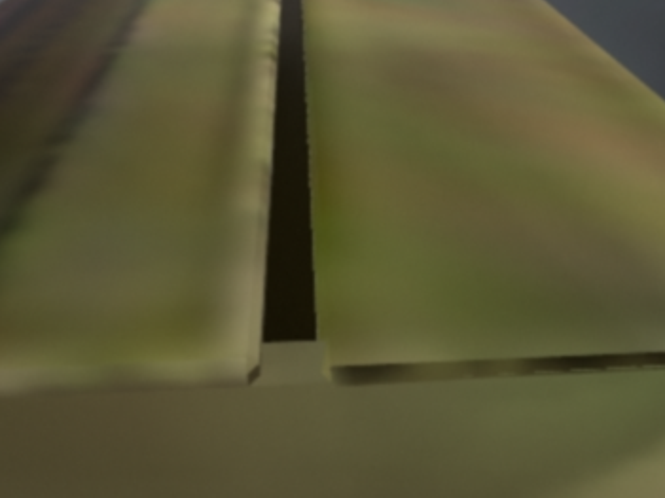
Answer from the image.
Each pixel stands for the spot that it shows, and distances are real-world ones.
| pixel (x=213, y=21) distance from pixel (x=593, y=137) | 5cm |
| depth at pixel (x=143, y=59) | 6cm |
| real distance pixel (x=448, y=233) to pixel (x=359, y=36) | 4cm |
